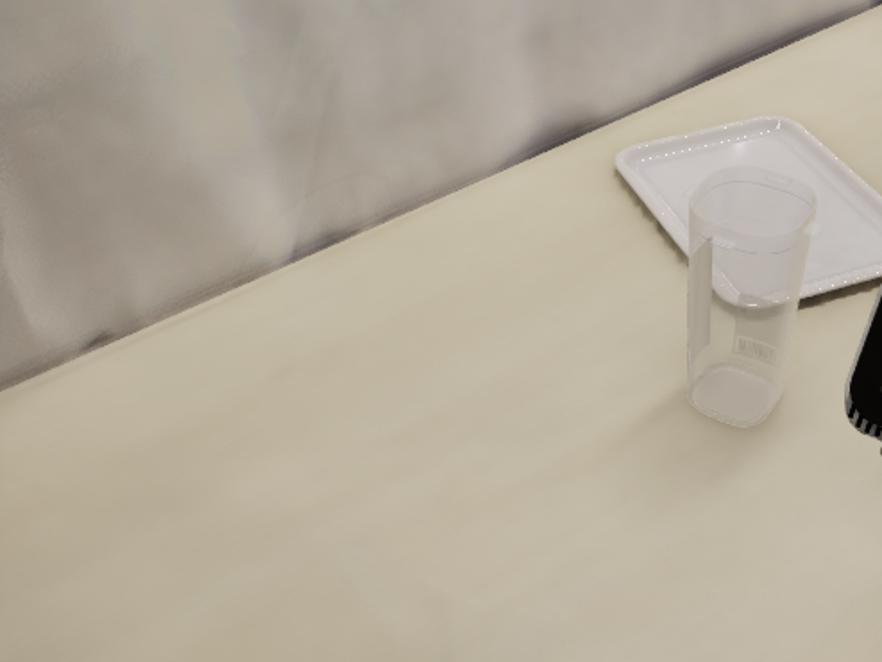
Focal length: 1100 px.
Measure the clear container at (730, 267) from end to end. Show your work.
Real size ~ 17.5 cm
Opposite edges: (752, 166), (758, 422)
Apparent size = sqrt((758 - 752)**2 + (422 - 166)**2) = 256 px
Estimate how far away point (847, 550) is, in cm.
67.7
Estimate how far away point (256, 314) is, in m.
0.870
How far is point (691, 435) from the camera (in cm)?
75.6
